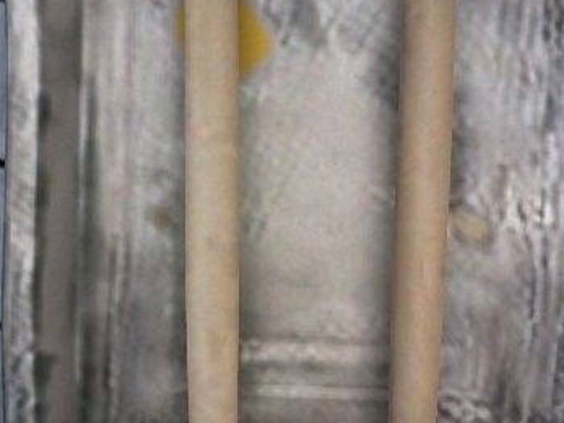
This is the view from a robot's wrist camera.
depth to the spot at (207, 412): 176 mm
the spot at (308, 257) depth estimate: 204 mm
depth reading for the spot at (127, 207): 201 mm
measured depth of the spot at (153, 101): 201 mm
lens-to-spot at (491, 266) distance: 207 mm
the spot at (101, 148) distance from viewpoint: 201 mm
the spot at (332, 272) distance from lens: 205 mm
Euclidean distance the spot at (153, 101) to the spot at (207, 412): 91 mm
